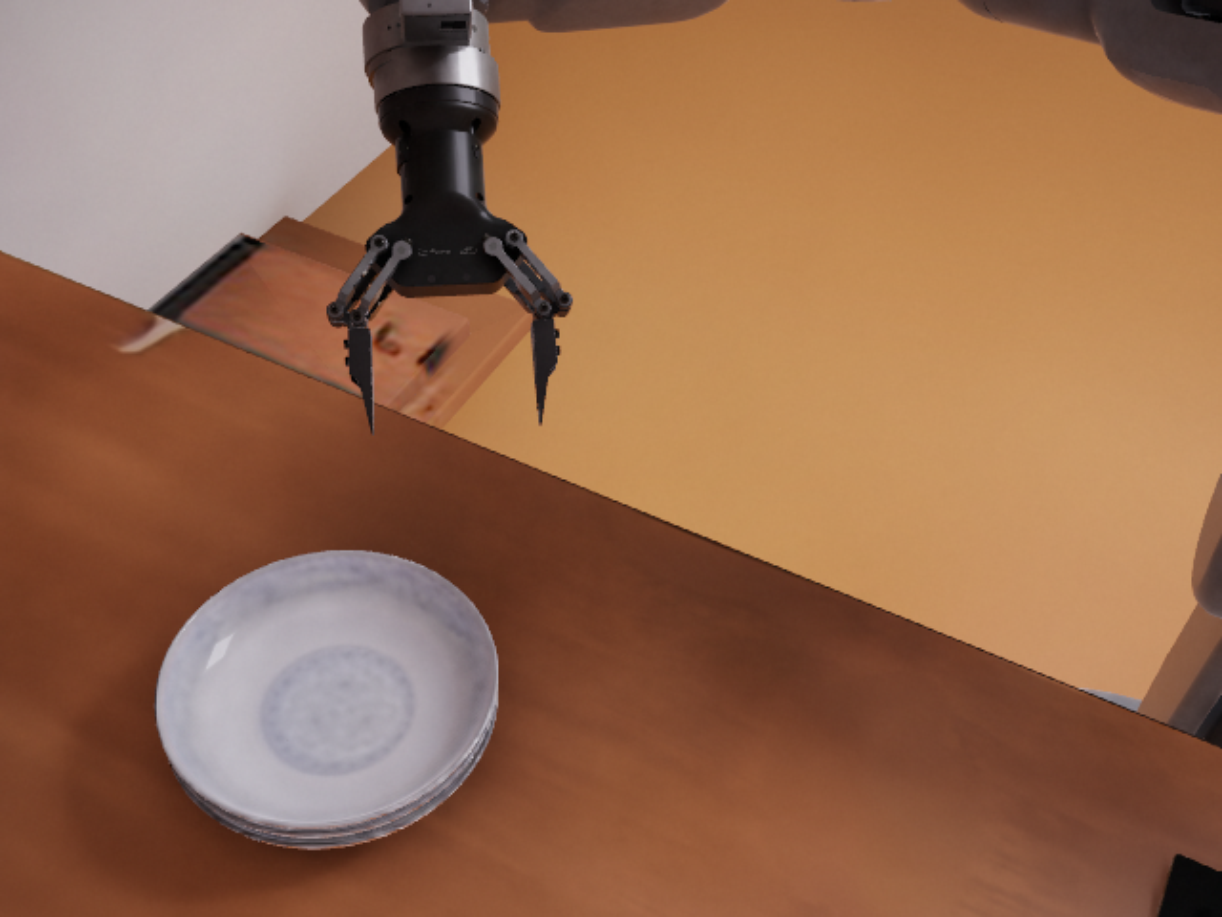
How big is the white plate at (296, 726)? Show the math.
True span ≈ 20.5 cm
Edges: (155, 689), (498, 689)
Span in pixels = 498 - 155 = 343 px
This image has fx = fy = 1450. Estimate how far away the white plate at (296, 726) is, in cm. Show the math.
Depth = focal length * true span / span in pixels = 1450 * 20.5 / 343 = 86.7 cm
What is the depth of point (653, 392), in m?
2.44
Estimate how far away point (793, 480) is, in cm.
230.1
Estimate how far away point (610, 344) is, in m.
2.52
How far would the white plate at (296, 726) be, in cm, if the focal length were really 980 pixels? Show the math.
Depth = focal length * true span / span in pixels = 980 * 20.5 / 343 = 58.6 cm
